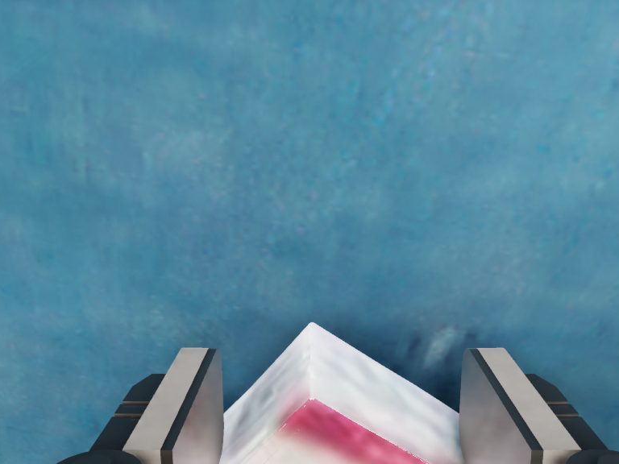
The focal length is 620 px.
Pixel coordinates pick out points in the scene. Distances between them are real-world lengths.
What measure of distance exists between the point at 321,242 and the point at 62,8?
6.2cm

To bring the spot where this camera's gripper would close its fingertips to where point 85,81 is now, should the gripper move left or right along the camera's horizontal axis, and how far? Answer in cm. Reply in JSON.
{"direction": "left", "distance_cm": 4.4}

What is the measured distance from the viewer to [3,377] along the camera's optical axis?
0.487 ft

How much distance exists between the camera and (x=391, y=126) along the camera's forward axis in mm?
110

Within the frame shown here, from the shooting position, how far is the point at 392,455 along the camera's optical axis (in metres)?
0.11

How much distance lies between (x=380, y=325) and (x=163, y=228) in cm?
5.1

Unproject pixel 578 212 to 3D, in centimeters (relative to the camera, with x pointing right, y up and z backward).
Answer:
(5.2, 0.4, -12.0)

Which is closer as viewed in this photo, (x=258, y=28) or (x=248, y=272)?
(x=258, y=28)

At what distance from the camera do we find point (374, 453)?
0.366 feet

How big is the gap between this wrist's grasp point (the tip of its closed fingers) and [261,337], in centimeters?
3.1

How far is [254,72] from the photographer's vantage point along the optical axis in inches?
4.11

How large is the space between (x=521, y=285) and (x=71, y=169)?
0.09 m

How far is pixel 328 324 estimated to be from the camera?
13.8 centimetres

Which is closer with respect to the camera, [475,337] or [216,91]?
[216,91]

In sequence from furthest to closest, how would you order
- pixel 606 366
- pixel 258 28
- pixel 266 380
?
pixel 606 366 > pixel 266 380 > pixel 258 28

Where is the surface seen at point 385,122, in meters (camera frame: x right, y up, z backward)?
(0.013, 0.019, -0.109)

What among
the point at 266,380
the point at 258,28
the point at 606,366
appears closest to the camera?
the point at 258,28

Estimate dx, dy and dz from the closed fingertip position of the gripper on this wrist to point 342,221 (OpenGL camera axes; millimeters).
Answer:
(0, 34, -6)

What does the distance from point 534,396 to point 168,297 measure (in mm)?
76

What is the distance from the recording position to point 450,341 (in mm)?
140

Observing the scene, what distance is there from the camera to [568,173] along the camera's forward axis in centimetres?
11.5

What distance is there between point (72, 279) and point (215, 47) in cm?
6.0

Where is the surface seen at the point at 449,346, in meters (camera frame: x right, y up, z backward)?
(0.032, -0.026, -0.141)

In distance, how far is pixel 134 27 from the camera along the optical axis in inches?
3.95

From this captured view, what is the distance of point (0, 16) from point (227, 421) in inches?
3.39

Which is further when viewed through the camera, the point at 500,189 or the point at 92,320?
the point at 92,320
